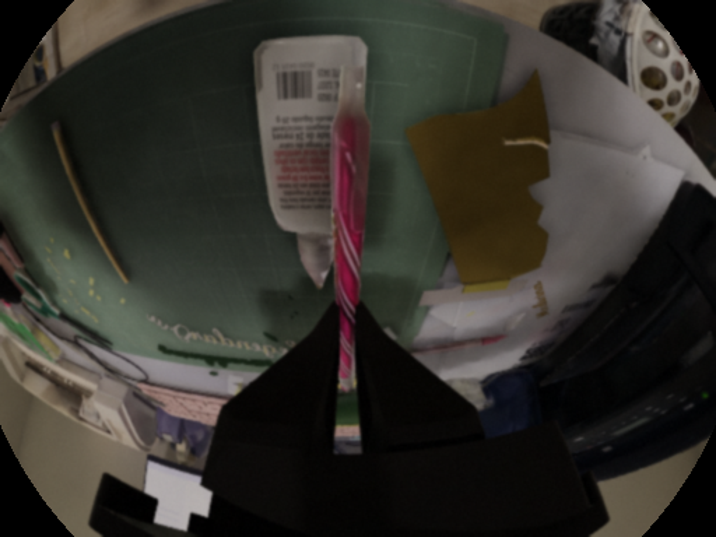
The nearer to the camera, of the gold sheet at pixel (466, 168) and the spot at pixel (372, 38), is the spot at pixel (372, 38).
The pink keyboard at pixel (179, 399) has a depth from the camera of 32.2 cm.
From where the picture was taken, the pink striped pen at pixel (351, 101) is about 5.3 cm away.
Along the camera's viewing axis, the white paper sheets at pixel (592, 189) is 11.7 cm out.
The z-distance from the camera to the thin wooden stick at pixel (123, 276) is 14.4 cm.
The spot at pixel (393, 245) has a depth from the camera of 14.6 cm.
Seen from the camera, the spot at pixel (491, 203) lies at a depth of 12.5 cm.
